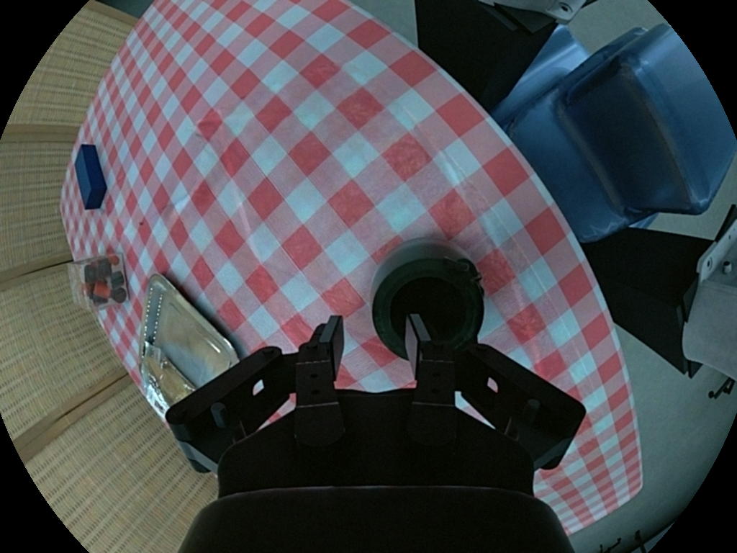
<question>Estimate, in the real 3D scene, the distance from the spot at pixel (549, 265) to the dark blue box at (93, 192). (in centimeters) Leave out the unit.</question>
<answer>62.9</answer>
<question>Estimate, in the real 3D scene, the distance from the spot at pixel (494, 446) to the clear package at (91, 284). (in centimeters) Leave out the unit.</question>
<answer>48.4</answer>
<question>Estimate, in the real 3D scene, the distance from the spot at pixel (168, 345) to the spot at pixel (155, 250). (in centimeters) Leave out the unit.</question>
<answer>14.1</answer>
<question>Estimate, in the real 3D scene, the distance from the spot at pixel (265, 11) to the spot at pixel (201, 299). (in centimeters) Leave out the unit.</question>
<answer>35.3</answer>
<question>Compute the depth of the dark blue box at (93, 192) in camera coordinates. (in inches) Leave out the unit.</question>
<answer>10.4</answer>
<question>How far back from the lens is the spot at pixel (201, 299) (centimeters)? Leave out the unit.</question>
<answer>28.1</answer>
